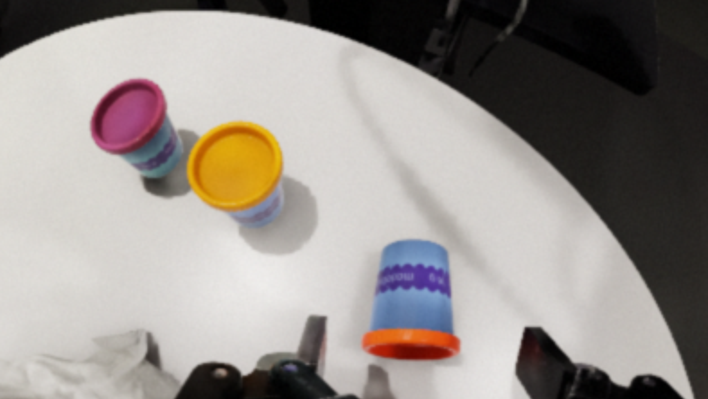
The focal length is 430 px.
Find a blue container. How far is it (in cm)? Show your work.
Position in the image: (410, 272)
Edges: (375, 285), (450, 287)
Size in pixels = √((450 - 375)² + (287 - 285)²) = 75 px
True size ≈ 3.9 cm
Depth = focal length × true size / size in pixels = 430 × 3.9 / 75 = 22.4 cm
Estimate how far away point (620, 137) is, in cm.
111.6
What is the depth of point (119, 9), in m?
1.230
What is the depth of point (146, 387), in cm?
20.8
